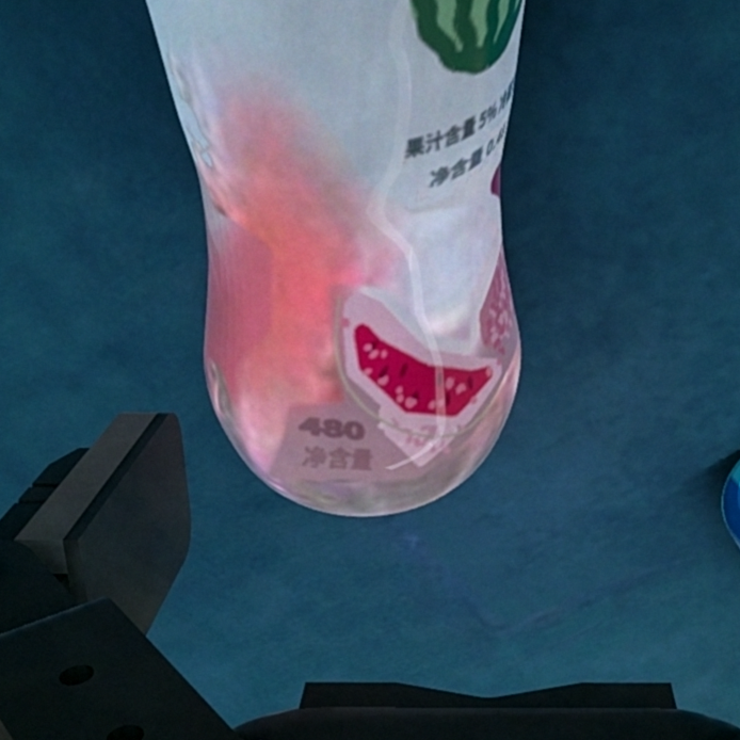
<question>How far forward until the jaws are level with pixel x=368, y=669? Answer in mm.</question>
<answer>about 182 millimeters</answer>
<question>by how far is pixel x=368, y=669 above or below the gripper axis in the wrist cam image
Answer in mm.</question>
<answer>down: 171 millimeters</answer>
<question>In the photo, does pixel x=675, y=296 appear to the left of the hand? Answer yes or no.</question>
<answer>no</answer>
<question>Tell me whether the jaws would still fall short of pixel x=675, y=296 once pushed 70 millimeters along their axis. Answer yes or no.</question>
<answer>yes</answer>
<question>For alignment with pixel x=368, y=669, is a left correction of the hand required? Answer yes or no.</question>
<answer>yes</answer>
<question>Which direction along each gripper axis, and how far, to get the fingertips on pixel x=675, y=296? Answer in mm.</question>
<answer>right: 49 millimeters, down: 17 millimeters, forward: 136 millimeters</answer>
